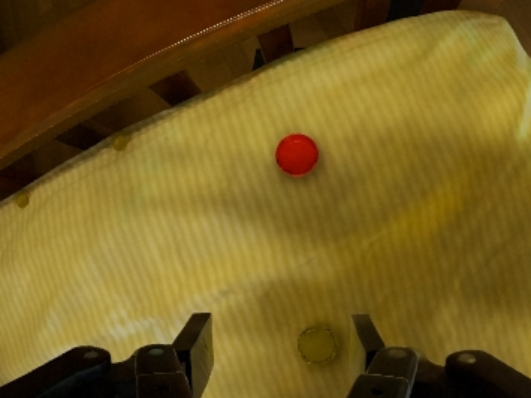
I'm about to grab the round game chip seen at (293, 153). How wide is it? Tell me briefly. -> 3.2 cm or so.
